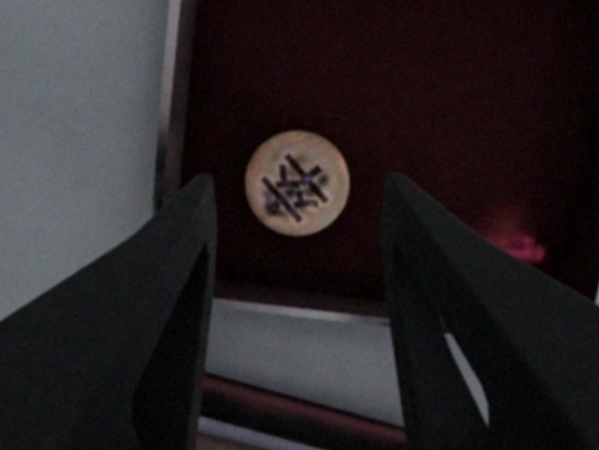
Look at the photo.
How far is the spot at pixel (415, 61) from where the picture was taken in inches?
5.8 inches.
depth of the spot at pixel (308, 421)
[inches]
6.2 inches.
For this image, determine the depth of the spot at pixel (536, 45). [inches]
5.7 inches.
Please report the distance between the lens and the spot at pixel (184, 301). [inches]
4.2 inches.
Checking: how far is the spot at pixel (494, 164) from my camera right now in inches?
6.0 inches.
